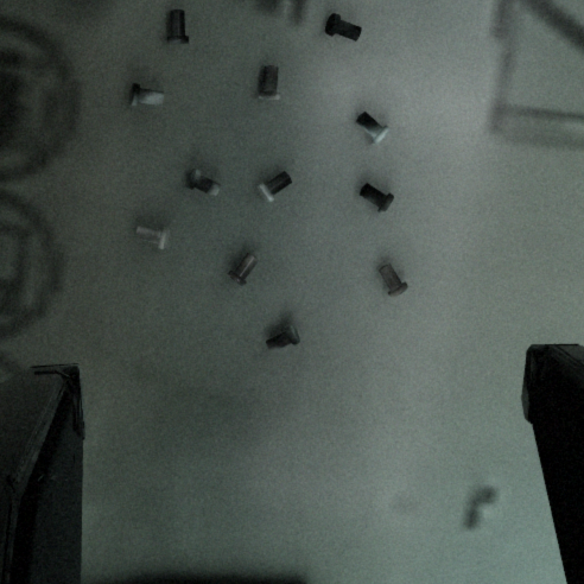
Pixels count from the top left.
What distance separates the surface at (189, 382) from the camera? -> Approx. 16.2 cm.
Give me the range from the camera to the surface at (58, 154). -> Approx. 15.4 cm.
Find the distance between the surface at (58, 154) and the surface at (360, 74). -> Approx. 3.3 cm.
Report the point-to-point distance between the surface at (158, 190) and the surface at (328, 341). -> Approx. 2.5 cm.
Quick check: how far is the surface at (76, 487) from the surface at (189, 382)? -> Approx. 6.9 cm.
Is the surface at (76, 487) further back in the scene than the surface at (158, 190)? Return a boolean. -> False
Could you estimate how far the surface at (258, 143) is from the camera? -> Approx. 15.6 cm.
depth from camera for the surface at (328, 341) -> Approx. 16.2 cm.
